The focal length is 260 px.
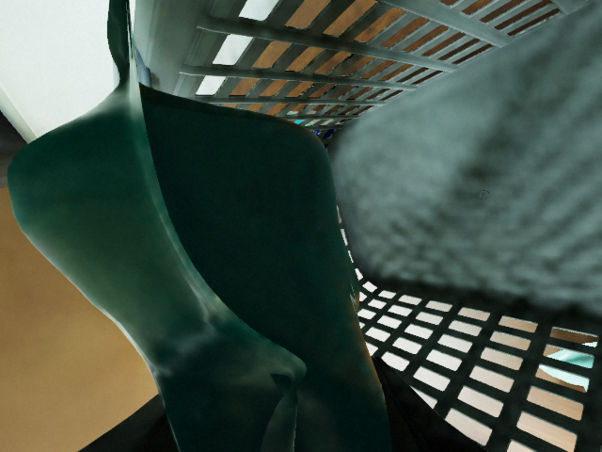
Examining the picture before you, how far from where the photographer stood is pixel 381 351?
0.870 ft

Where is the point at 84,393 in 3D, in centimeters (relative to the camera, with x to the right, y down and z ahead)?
(-56.8, 43.7, 69.3)

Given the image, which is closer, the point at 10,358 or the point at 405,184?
the point at 405,184

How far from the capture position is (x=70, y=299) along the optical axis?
706 millimetres

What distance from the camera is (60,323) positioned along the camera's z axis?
2.259 ft

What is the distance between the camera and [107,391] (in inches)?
28.37

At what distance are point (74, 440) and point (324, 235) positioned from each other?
100.0 centimetres

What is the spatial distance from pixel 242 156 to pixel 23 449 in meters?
1.012

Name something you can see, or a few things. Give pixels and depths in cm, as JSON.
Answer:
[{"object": "grey plastic basket", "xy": [417, 169], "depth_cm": 29.4}]

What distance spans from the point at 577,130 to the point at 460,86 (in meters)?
0.092

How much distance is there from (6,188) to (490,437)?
1.029m

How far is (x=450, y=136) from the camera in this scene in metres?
0.257

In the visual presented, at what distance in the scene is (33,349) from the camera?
652mm

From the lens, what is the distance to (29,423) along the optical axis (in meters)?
0.628

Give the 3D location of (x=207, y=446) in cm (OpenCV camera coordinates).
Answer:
(-1.5, 3.6, 4.3)

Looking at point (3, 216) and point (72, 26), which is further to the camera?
point (3, 216)

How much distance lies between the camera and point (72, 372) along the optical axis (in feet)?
2.253

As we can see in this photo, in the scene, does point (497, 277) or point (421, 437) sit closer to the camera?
point (421, 437)
